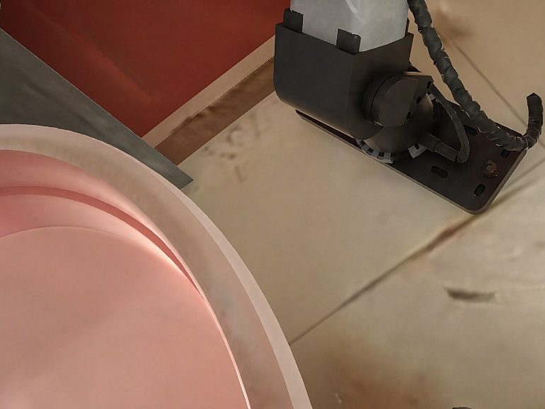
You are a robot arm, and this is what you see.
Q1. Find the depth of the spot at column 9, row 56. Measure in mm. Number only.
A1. 409

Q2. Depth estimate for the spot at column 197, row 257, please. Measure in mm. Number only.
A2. 139

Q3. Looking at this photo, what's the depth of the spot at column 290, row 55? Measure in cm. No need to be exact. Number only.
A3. 39

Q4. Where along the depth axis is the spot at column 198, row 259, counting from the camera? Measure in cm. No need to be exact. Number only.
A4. 14

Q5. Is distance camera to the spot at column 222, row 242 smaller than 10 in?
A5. Yes

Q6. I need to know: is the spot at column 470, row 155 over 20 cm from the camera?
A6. Yes

